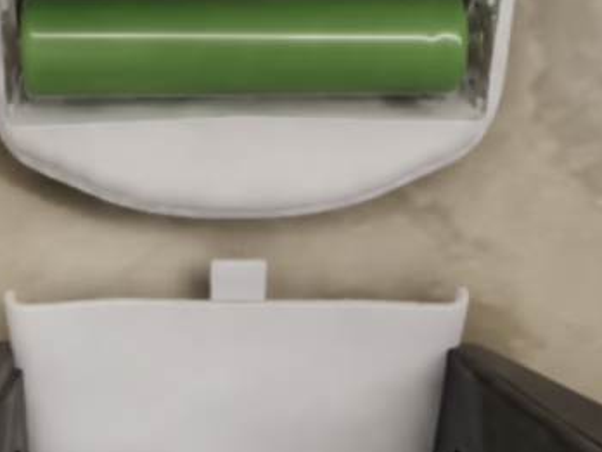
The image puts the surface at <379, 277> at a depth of 0.15 meters.
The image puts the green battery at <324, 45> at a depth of 0.12 meters.
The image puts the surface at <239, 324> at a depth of 0.13 meters.
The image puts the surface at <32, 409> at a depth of 0.14 meters.
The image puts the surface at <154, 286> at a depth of 0.14 meters.
